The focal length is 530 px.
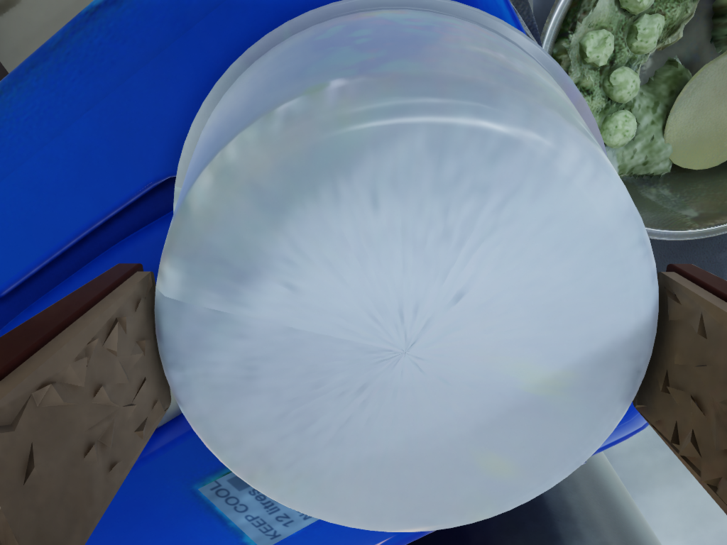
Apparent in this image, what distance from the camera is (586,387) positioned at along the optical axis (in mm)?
74

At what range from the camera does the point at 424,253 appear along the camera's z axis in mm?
67

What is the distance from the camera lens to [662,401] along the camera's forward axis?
0.243 feet

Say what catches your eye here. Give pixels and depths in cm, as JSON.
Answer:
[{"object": "round whitish container", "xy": [393, 295], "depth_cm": 6.9}]

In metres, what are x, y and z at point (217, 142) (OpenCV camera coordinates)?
(-0.020, -0.018, 0.073)

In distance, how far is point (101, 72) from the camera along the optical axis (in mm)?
139

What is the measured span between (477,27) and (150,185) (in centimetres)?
10.0

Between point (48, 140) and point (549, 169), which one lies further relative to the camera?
point (48, 140)

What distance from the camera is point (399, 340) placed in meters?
0.071

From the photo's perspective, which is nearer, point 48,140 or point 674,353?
point 674,353

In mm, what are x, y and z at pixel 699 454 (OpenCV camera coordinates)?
(42, 23, 66)

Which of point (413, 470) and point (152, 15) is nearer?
point (413, 470)

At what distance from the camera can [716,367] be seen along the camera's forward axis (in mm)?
63

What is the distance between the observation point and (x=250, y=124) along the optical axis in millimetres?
67

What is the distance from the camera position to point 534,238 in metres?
0.066

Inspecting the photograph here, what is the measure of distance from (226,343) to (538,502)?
0.312m

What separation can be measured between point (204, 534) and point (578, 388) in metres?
0.185

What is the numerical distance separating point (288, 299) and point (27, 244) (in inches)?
4.99
